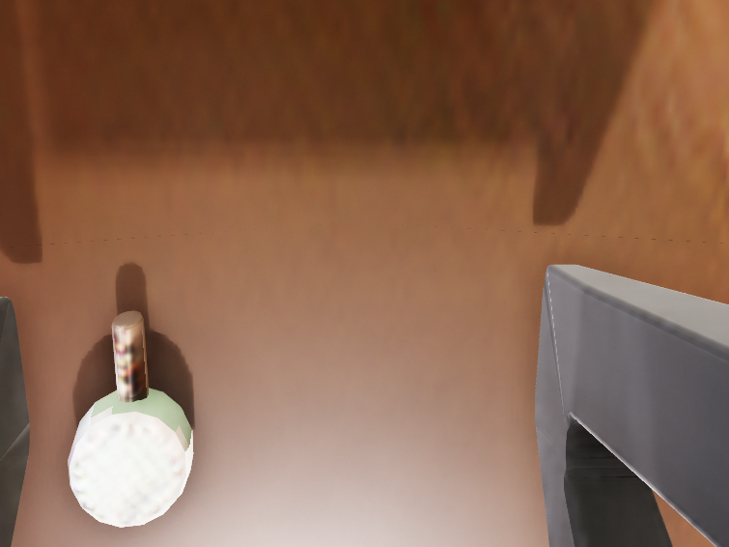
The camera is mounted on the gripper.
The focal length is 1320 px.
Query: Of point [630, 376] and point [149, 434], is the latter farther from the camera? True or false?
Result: true
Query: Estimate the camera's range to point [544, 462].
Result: 0.105 metres
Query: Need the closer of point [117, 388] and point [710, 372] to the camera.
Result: point [710, 372]
